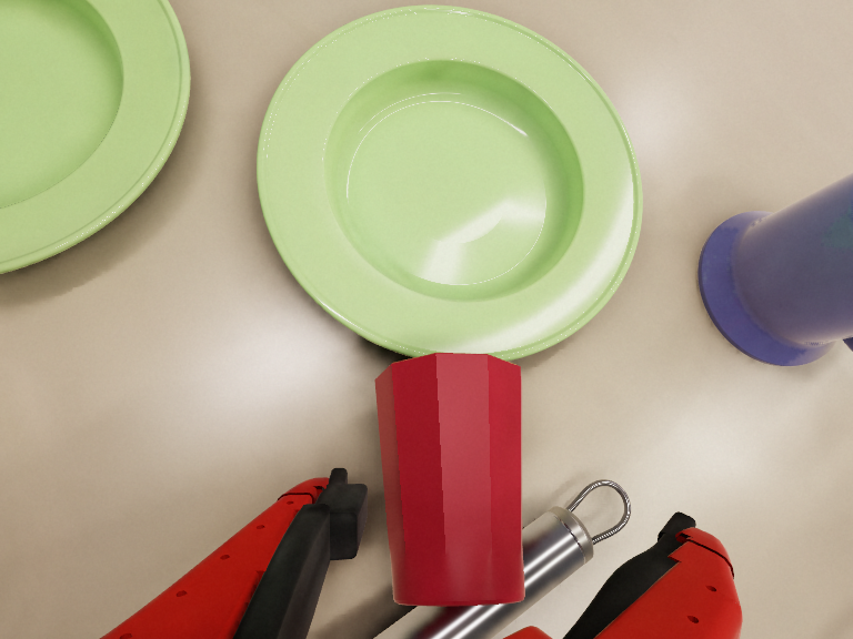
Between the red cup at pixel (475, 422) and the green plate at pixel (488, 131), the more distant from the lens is the green plate.
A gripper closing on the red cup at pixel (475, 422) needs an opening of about 1.3 inches.
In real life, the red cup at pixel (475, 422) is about 2.2 inches long.
